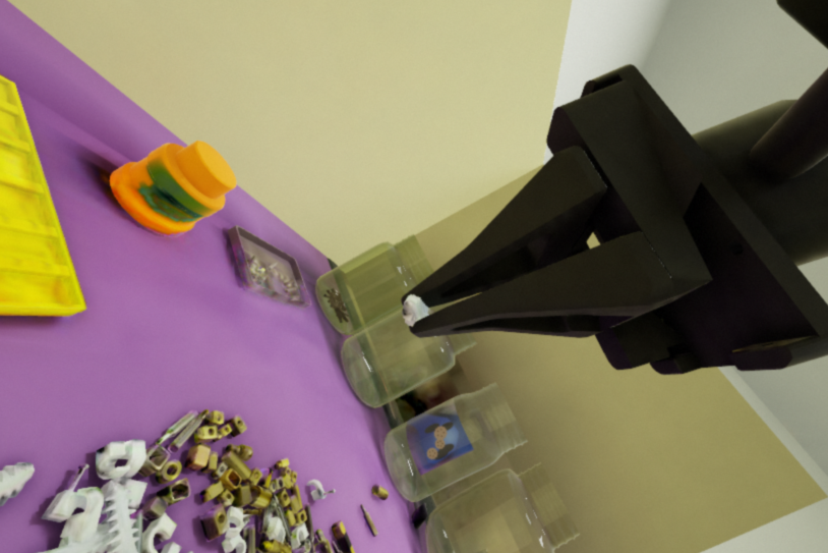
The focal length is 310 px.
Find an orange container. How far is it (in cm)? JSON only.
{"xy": [186, 189], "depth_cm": 20.9}
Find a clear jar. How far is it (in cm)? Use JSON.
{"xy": [373, 373], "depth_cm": 38.5}
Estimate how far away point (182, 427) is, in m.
0.167
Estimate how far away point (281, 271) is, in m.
0.371
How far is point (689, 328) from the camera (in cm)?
11.4
